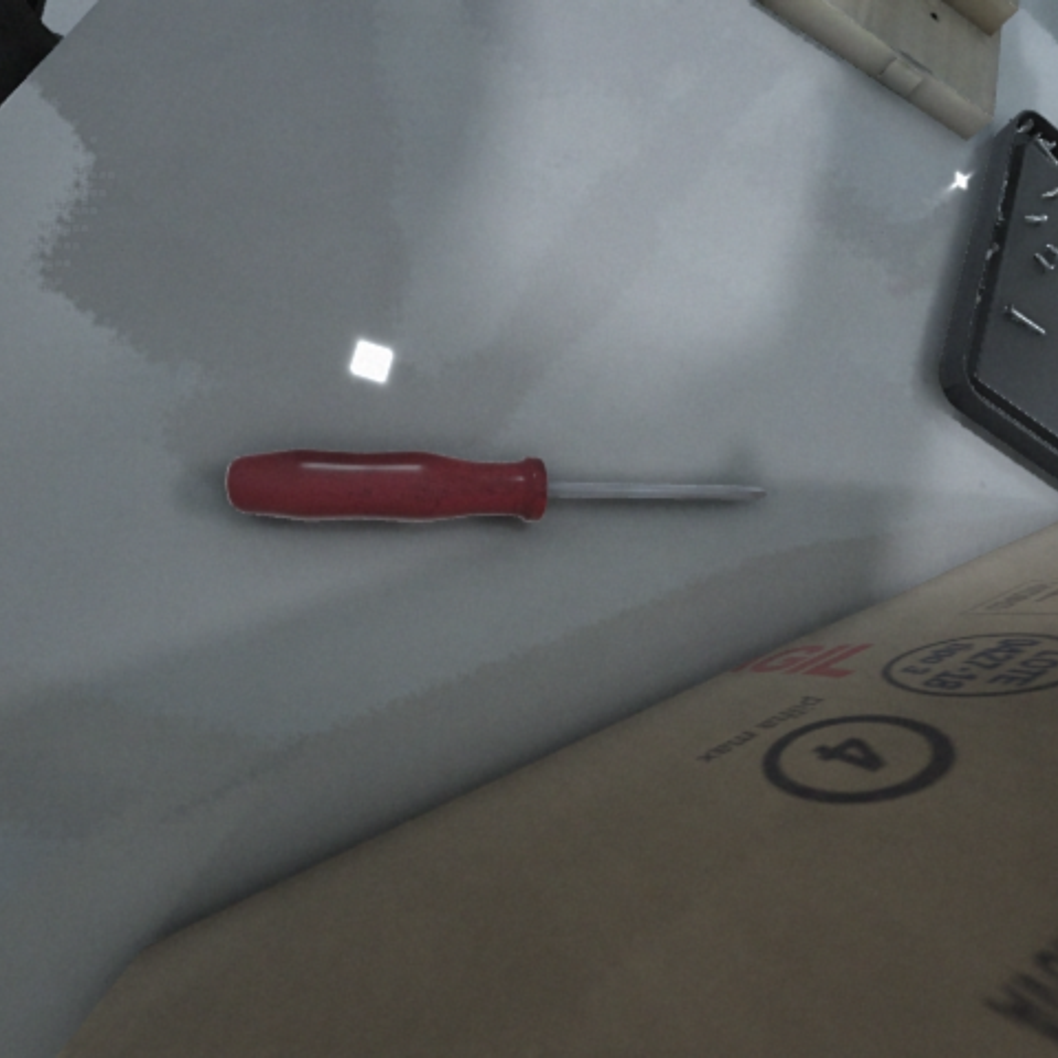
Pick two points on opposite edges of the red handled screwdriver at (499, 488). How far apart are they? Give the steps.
Real span ≈ 19.4 cm
Edges: (225, 483), (766, 494)
Span in pixels = sqrt((766 - 225)^2 + (494 - 483)^2) = 541 px
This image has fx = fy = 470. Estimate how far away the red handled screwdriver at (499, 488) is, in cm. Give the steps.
Distance = focal length * real span / span in pixels = 470 * 19.4 / 541 = 16.9 cm
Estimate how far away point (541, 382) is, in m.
0.190
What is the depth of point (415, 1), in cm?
20.3
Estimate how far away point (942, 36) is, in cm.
27.8
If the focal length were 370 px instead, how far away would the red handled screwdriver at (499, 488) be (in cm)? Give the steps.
Distance = focal length * real span / span in pixels = 370 * 19.4 / 541 = 13.3 cm
